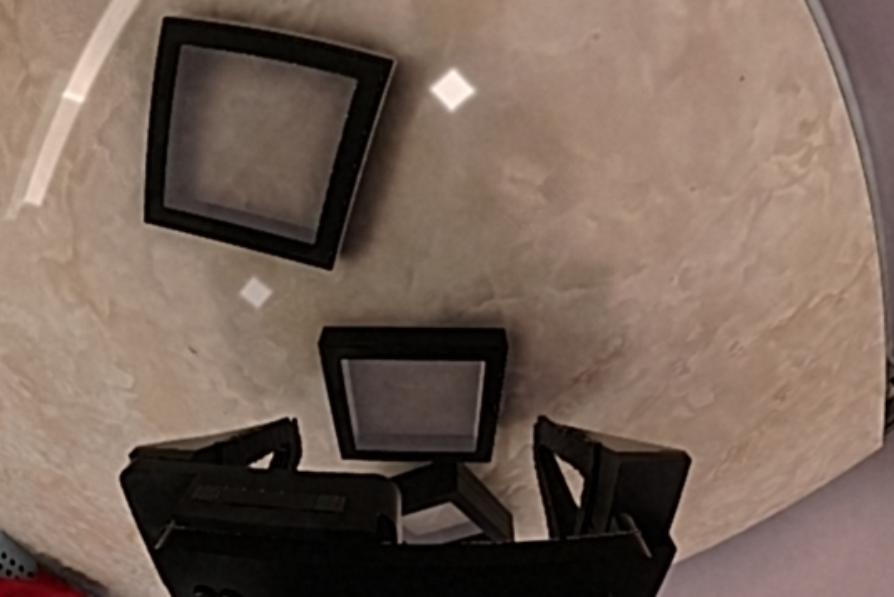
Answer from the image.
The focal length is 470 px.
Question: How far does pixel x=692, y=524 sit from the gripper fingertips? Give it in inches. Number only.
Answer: 9.2

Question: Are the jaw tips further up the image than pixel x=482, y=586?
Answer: yes

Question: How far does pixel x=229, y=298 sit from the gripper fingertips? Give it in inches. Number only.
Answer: 3.5

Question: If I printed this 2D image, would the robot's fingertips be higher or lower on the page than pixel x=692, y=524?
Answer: higher

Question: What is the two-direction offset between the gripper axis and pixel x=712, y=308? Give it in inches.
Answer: 4.8 right, then 2.1 up

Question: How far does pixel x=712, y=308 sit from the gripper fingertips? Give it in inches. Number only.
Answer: 5.2

